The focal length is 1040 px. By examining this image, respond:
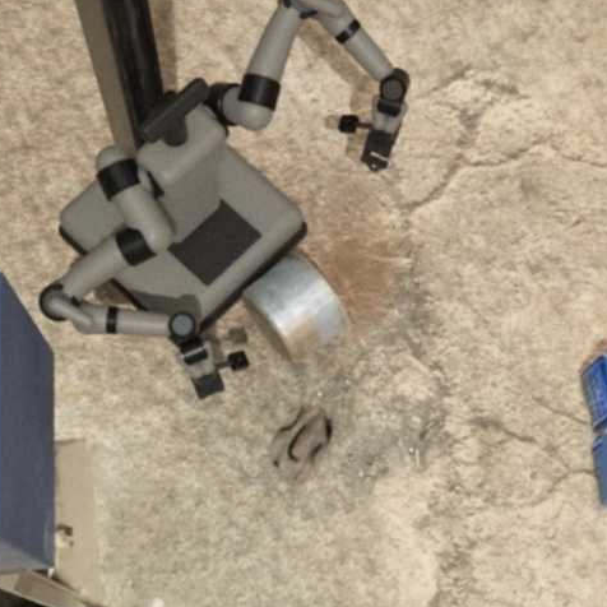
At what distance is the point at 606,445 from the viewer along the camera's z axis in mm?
2619

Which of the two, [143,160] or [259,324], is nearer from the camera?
[143,160]

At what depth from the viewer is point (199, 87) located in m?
2.205

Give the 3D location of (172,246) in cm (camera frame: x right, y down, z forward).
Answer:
(-33.6, -14.5, 268.6)

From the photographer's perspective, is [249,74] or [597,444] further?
[597,444]

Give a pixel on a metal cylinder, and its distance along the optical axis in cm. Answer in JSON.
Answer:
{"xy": [296, 328], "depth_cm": 260.0}

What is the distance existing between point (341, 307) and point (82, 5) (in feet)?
3.240

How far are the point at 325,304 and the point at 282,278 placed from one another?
0.419 ft

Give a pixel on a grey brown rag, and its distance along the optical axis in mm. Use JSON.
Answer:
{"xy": [295, 453], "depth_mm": 2683}

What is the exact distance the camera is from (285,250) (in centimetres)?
280.9

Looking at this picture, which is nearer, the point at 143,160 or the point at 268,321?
the point at 143,160

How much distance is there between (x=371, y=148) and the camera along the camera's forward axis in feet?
8.296

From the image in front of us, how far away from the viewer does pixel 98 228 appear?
8.872 ft

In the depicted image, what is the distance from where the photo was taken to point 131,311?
236.1 centimetres

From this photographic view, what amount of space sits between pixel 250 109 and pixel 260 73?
0.262ft

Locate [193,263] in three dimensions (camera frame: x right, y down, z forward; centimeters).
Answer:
(-28.2, -10.2, 267.2)

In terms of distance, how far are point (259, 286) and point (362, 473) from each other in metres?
0.565

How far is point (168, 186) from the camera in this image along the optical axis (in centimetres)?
231.0

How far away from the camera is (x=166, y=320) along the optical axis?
235.5 centimetres
